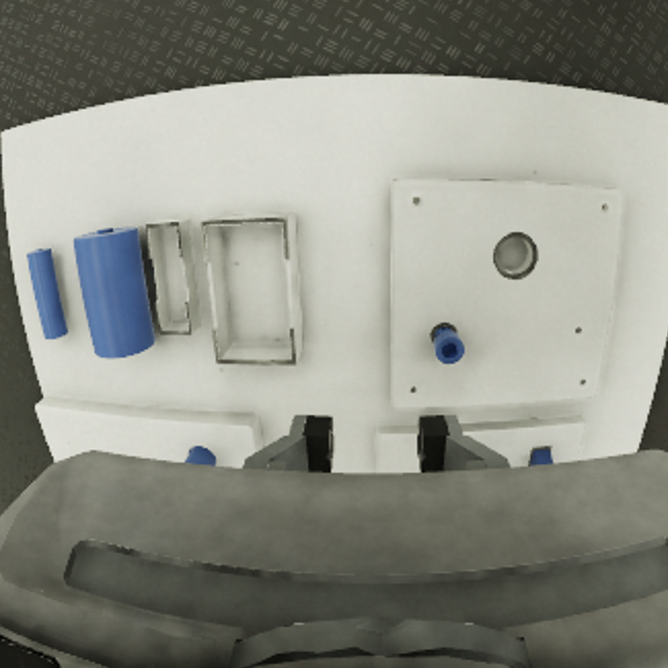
Q1. Let me know whether the point at (163, 434) is farther from the camera than 40 centimetres. Return a boolean.
A1. False

Q2. Let me know whether the thin blue rod seen at (42, 274) is farther from the camera than 30 centimetres. Return a boolean.
A2. False

Q3. Let me know whether the large blue cylinder seen at (103, 297) is farther from the camera than 30 centimetres. Return a boolean.
A3. False

Q4. Let me know whether the point at (375, 650) is farther from the camera than 10 centimetres. Return a boolean.
A4. False

Q5. Let me know whether the point at (247, 558) is farther from the camera than 17 centimetres. Return a boolean.
A5. False

Q6. Let me know whether the point at (336, 177) is farther from the camera than 40 centimetres. Return a boolean.
A6. False

Q7. Determine whether the point at (391, 114) is positioned farther from the camera than the point at (231, 348). Return a boolean.
A7. False

Q8. Camera distance of the point at (488, 114)? Measure in centimetres. Leave out the unit.
A8. 16.9

